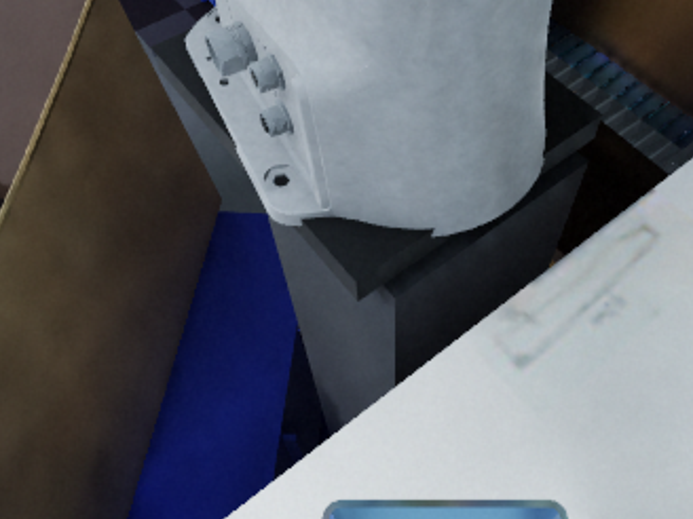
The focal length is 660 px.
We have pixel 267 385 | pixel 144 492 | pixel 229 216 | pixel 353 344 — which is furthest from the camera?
pixel 229 216

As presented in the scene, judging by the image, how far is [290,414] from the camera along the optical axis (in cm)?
73.3

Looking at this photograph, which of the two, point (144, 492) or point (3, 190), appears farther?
point (3, 190)

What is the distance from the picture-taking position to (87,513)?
0.585 metres

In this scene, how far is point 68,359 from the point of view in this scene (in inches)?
21.27

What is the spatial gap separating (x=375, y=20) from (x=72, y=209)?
1.212 ft

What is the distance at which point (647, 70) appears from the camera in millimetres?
1048

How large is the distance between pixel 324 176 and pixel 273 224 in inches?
6.31

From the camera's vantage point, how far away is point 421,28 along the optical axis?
0.235 metres

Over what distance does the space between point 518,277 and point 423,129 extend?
18.7 centimetres

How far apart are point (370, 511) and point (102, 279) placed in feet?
1.665

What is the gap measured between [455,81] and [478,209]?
80 millimetres

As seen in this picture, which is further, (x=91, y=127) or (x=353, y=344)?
(x=91, y=127)

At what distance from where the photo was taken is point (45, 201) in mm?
497

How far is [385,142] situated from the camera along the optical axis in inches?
11.16

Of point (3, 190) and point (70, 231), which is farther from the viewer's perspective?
point (3, 190)

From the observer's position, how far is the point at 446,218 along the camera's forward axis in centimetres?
31.7

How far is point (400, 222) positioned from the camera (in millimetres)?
319

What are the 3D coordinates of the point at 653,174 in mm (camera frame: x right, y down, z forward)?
(335, -93, 690)

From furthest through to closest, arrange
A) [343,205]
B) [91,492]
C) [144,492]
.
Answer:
[144,492], [91,492], [343,205]

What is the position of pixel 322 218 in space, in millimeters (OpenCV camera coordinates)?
(-11, -20, 327)

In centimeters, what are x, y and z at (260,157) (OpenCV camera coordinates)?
(-4.3, -5.3, 34.5)

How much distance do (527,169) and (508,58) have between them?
81 millimetres
